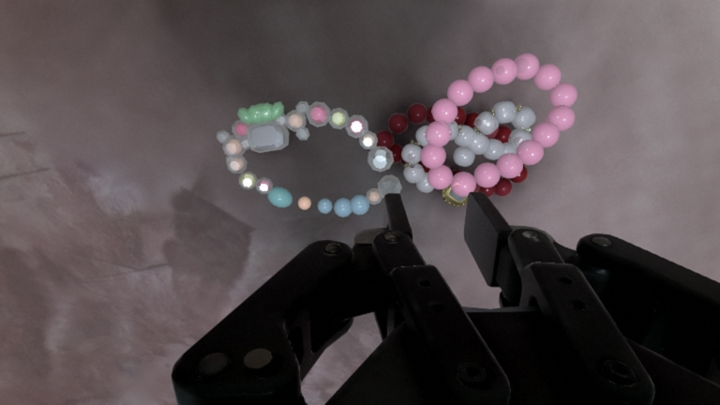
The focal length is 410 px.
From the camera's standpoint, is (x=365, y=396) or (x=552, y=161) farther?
(x=552, y=161)

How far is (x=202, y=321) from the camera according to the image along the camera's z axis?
25.8 centimetres

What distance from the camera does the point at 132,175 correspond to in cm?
22.3

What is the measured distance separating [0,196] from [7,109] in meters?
0.050

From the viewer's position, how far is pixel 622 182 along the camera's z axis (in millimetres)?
227

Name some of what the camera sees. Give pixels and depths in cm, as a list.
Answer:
- white bead bracelet [502,112]: 19.4 cm
- pink bead bracelet [531,151]: 19.1 cm
- red bead bracelet [418,112]: 20.1 cm
- colourful charm bracelet [254,126]: 20.4 cm

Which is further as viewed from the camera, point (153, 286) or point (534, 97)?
point (153, 286)

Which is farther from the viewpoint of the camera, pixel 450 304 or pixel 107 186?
pixel 107 186

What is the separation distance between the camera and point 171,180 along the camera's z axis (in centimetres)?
22.4

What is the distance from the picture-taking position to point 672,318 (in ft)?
0.334

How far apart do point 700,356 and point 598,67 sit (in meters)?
0.147

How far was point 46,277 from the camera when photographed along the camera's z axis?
0.245 meters

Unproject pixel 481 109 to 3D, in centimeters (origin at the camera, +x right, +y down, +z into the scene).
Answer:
(6.2, -4.8, 21.1)

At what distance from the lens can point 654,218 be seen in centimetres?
23.6

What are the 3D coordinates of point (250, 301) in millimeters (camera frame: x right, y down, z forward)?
(-25, 23, 96)

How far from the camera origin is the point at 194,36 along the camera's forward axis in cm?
19.5

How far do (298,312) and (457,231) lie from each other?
0.516 feet

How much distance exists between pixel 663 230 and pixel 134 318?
32.1 centimetres
